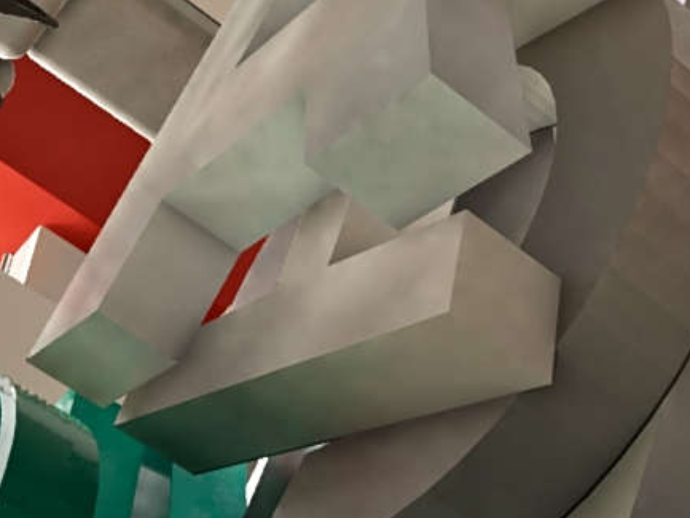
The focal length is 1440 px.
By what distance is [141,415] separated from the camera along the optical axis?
0.713 m

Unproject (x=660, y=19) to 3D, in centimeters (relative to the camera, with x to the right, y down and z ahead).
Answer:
(13.5, -10.3, 62.5)

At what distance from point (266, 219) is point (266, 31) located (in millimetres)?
110

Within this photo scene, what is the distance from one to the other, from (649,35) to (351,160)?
0.503 feet

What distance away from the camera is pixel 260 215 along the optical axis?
2.309 feet

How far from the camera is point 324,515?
61.6 centimetres

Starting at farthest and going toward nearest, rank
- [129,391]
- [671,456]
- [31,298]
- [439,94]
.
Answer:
[31,298] > [129,391] > [671,456] > [439,94]

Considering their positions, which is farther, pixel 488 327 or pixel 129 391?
pixel 129 391

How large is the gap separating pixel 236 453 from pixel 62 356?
0.106 metres

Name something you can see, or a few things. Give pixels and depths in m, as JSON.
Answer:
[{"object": "silver metal letter", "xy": [300, 105], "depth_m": 0.636}]

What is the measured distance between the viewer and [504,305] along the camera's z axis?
53.8 centimetres

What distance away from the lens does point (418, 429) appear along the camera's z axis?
59.4 cm

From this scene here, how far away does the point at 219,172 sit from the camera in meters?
0.686

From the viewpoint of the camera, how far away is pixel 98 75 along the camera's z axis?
186.9 cm

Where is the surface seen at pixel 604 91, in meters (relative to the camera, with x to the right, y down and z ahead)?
(0.112, -0.072, 0.629)

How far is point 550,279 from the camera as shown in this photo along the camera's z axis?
56.5cm

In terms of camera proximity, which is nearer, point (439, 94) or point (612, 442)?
point (439, 94)

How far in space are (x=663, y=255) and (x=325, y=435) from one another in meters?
0.178
